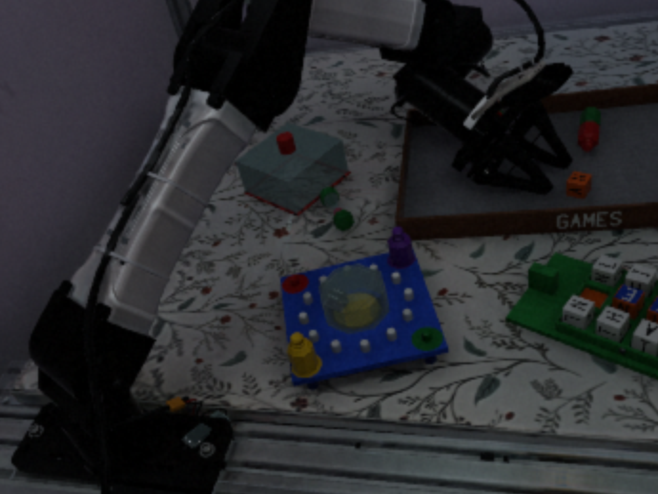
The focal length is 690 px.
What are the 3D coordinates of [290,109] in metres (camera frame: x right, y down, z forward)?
(-0.063, -0.205, 1.037)

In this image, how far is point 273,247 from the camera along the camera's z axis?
797 mm

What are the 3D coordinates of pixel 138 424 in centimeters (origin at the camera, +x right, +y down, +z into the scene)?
(-16.6, 15.3, 57.3)

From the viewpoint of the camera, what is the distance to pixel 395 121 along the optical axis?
3.132 ft

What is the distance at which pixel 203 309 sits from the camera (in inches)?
29.05

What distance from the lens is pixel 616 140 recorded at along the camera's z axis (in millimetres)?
818

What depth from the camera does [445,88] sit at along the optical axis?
76.0 cm

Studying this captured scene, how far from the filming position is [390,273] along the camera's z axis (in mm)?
684

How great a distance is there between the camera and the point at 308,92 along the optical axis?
1068mm

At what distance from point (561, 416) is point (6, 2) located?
0.739m

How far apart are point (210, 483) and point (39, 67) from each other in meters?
0.570

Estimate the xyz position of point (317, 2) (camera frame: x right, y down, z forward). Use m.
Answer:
(-0.013, -0.202, 0.577)

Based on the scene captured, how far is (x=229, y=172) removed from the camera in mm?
937

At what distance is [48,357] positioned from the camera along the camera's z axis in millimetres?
517
